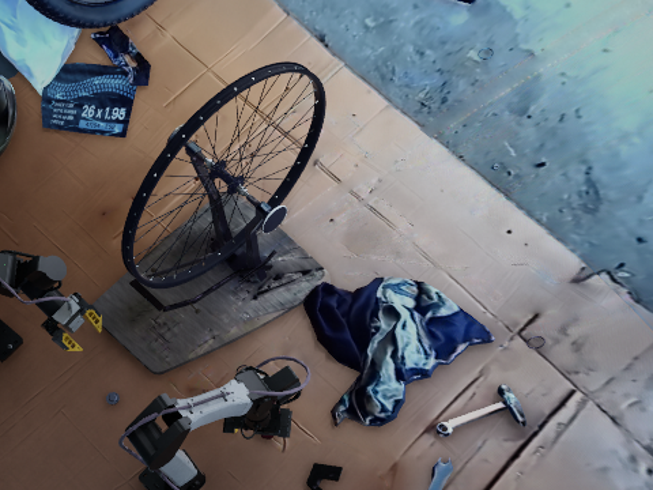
Taking depth into account, what's the distance between the crumpled black wrapper at (114,40) and the blue rag at (402,335)?
A. 0.5 metres B. 2.2 metres C. 1.1 metres
C

Can you tell how far the blue spanner at (437,475) is from the camera?
A. 3.9 metres B. 2.1 metres
A

What's the camera depth reading for the blue rag at (402,335)?
A. 4.0 metres B. 2.5 metres
A

Depth estimate for the crumpled black wrapper at (114,40), please.
A. 2.7 metres B. 4.5 metres
B

